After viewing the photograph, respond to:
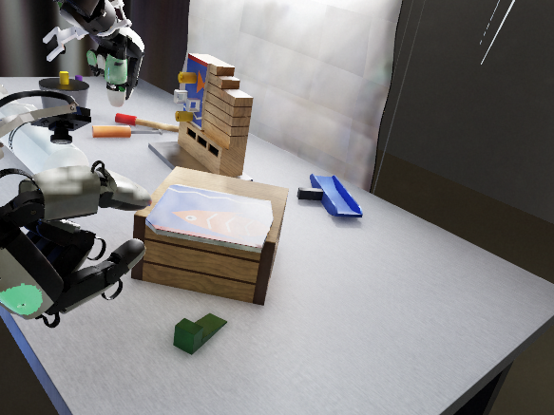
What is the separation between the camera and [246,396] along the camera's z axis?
0.432 metres

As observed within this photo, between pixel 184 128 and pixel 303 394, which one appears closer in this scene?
pixel 303 394

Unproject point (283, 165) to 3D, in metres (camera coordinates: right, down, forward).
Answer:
(0.013, -0.080, 0.962)

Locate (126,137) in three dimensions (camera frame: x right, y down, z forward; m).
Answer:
(-0.284, -0.133, 0.955)

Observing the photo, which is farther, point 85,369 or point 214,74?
point 214,74

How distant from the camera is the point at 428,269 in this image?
2.254 feet

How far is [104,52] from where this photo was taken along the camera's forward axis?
39.26 inches

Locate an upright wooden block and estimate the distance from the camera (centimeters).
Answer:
(213,79), 83.0 centimeters

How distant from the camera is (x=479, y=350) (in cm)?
54.3

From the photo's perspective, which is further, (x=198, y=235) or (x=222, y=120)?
(x=222, y=120)

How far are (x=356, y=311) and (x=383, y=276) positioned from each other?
95 millimetres

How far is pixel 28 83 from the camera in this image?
118.9 cm

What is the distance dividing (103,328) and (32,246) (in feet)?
0.474

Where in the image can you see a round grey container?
[48, 84]

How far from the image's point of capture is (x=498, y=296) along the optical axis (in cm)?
65.2

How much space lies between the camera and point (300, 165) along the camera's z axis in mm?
977

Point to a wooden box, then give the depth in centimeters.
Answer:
(175,210), 53.3 centimeters

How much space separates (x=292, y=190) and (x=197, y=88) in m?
0.239

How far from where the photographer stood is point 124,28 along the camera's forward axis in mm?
925

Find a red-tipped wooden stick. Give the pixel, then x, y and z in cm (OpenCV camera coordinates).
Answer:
(118, 117), at (-32.0, -18.2, 101.6)

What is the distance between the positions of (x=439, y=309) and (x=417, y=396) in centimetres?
16.1

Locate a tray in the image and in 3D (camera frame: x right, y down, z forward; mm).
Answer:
(335, 202), at (96, -8, 828)

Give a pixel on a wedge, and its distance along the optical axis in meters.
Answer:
[190, 333], 0.456 meters
